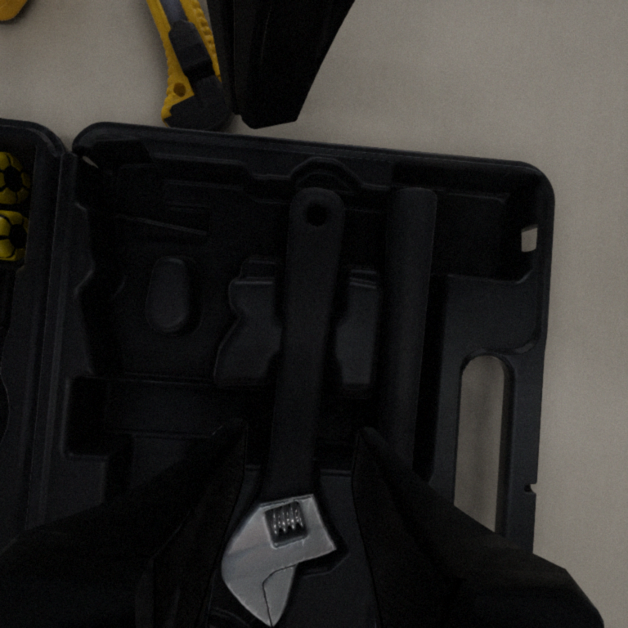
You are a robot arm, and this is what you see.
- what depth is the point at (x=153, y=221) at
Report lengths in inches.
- 6.6 in
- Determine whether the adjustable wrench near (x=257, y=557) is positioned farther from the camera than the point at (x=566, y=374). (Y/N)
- N
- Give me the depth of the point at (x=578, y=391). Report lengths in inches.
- 7.1 in
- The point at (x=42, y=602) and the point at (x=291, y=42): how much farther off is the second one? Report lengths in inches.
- 2.0 in
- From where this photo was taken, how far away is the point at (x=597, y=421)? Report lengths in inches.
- 7.1 in
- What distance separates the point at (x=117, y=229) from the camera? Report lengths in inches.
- 6.5 in
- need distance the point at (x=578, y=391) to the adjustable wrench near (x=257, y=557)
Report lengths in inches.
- 7.1 in
